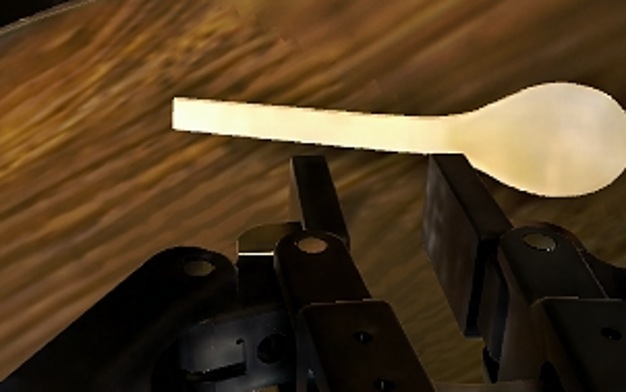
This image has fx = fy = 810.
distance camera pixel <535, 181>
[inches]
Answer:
Approximately 10.8 in.
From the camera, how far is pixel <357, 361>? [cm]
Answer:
Approximately 9.4 cm.
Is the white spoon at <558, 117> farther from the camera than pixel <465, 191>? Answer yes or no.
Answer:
Yes.
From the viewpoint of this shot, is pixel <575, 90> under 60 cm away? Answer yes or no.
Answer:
Yes.
